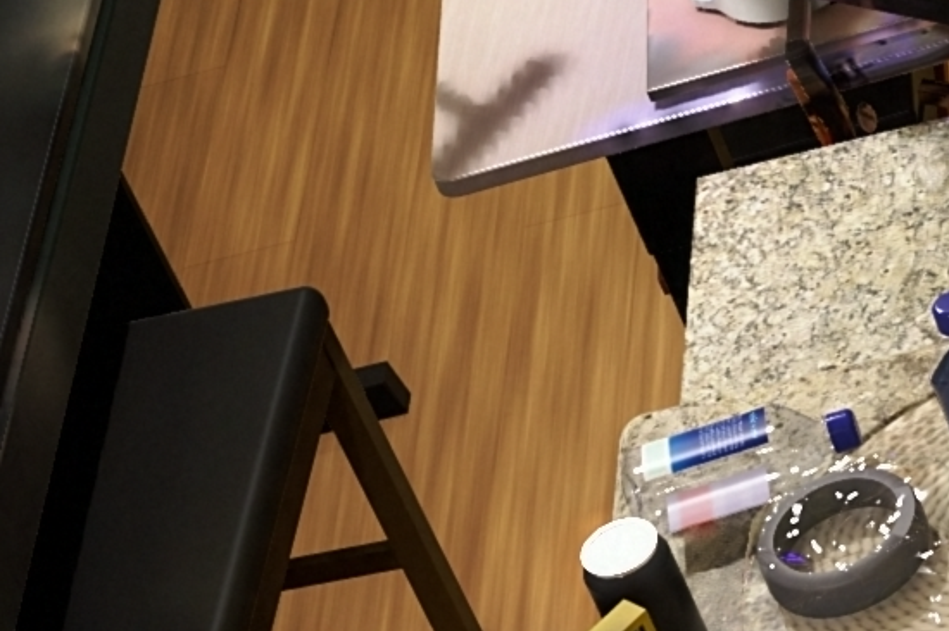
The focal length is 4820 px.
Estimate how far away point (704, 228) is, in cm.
412.6
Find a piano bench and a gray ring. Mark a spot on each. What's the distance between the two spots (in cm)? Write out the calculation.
Piano bench: pixel (211, 428), depth ≈ 476.2 cm
Gray ring: pixel (822, 526), depth ≈ 350.6 cm
Offset in the image plane ≈ 56.2 cm
Depth offset = 476.2 − 350.6 = 125.6 cm
Total distance = √(offset in the image plane² + depth offset²) = √(56.2² + 125.6²) = 137.6 cm
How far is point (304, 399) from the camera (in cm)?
480.0
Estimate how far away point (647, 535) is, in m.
3.44
